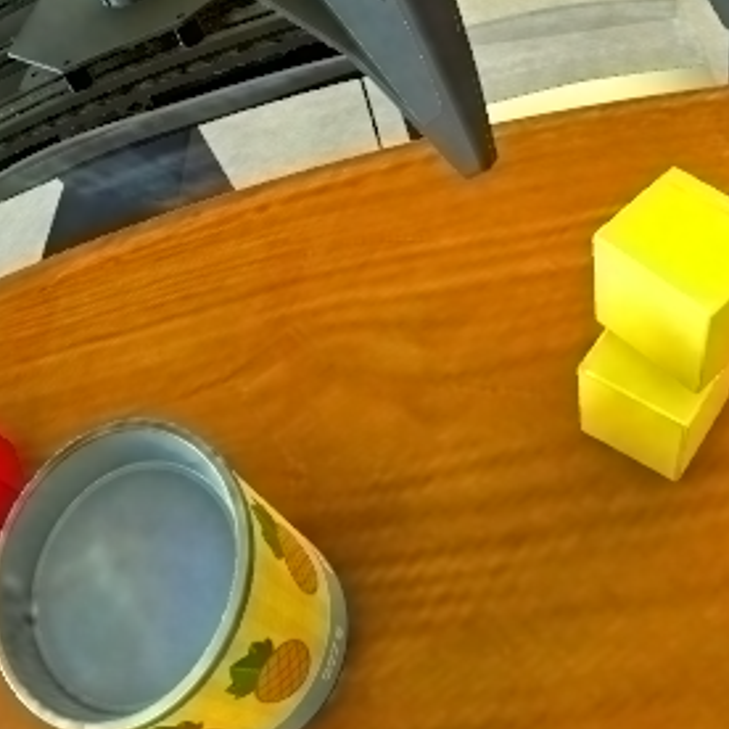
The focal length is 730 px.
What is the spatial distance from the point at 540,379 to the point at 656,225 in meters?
0.07

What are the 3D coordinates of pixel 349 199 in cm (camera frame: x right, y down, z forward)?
(-0.5, -5.8, 25.5)

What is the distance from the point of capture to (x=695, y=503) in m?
0.16

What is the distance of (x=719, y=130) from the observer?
8.86 inches

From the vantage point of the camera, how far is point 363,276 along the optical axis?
0.23 meters

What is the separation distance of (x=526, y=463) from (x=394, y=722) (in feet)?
0.24

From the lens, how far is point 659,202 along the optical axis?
0.459 ft

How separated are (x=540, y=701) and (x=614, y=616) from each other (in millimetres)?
26

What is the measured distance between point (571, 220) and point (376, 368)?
77 mm

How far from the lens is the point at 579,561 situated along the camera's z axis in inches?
6.41

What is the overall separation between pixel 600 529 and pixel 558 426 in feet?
0.10

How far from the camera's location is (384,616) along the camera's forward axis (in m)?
0.17

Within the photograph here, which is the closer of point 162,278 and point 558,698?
point 558,698

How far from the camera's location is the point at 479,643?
6.27 inches

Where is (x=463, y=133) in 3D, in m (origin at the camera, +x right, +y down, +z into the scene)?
(0.014, -0.034, 0.104)

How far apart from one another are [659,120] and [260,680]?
219 millimetres

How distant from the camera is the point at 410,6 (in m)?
0.08

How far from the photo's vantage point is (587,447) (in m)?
0.18

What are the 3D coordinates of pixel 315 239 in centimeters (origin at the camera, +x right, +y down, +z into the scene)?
(-1.7, -4.3, 24.8)
